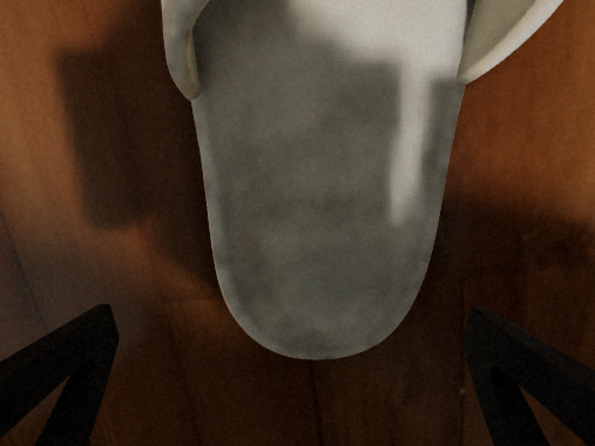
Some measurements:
pixel (241, 98) observed depth (metres)	0.124
pixel (583, 188)/pixel (141, 387) farther from lens	pixel (141, 387)
measured distance pixel (241, 98) to pixel (583, 188) (metres)	0.142
